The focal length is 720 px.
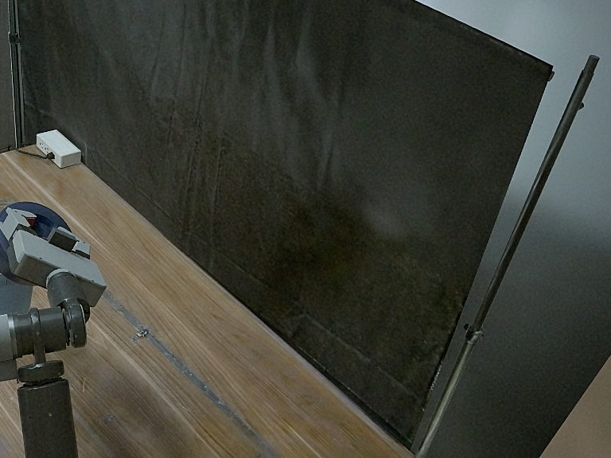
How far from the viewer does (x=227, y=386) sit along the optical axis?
1630mm

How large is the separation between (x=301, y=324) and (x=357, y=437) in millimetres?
308

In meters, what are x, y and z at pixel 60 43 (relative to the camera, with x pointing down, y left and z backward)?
(-0.524, 0.690, -2.008)

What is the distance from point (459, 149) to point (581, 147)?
2.249 ft

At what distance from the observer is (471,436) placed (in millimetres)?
2463

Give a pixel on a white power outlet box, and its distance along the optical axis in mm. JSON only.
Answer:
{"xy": [48, 139], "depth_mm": 2155}

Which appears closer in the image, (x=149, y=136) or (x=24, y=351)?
(x=24, y=351)

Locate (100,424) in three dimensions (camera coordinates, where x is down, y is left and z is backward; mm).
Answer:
(405, 425, -1478)

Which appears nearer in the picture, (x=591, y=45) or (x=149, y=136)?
(x=591, y=45)

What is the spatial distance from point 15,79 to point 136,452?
1.305 m

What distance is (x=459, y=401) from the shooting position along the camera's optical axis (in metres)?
2.448

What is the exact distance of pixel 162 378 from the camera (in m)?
1.607

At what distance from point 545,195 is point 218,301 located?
0.926m

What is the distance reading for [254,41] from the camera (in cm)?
154.4

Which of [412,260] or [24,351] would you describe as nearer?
[24,351]

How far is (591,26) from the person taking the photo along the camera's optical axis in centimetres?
175.4

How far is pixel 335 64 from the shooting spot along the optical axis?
1421 mm

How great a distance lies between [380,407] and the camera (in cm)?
167.4
